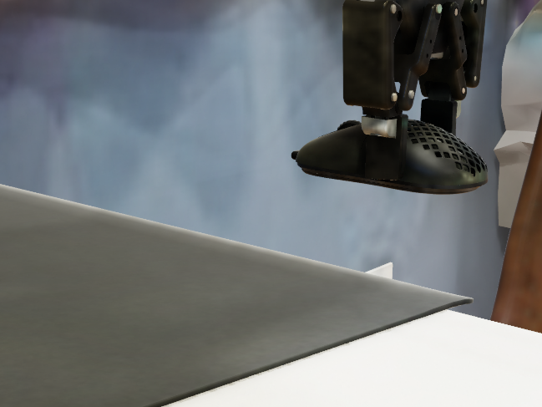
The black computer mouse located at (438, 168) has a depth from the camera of 29.9 inches.
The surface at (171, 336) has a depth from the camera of 21.3 inches.
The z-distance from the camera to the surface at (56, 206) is 30.4 inches.
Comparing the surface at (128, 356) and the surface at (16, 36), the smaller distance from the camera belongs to the surface at (128, 356).
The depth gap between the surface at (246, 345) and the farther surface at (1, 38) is 26.4 inches.
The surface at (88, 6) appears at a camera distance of 50.6 inches.
